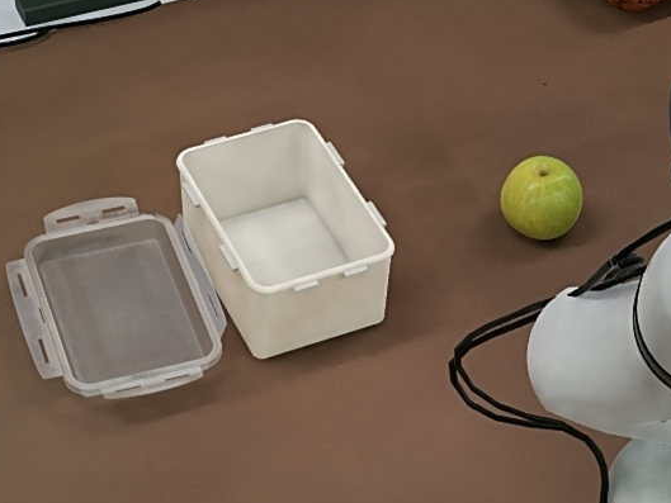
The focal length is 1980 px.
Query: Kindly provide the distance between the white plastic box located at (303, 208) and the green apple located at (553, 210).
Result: 0.26 meters
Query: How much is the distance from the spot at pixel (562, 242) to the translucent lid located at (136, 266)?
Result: I'd say 0.44 meters.
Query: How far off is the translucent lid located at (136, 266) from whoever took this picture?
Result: Estimated at 2.02 meters.
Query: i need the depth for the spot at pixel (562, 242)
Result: 2.06 meters.
